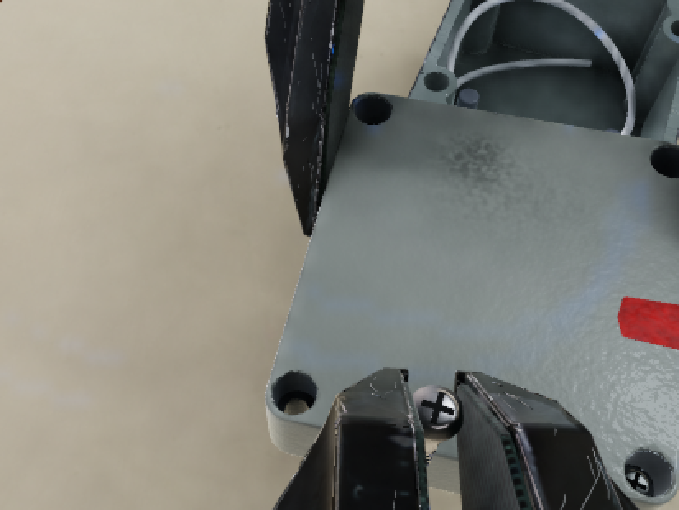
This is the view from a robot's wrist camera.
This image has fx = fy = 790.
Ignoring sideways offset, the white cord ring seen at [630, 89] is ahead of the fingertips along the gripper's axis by 6.9 in.
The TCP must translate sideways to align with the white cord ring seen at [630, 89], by 3.0 in to the right.
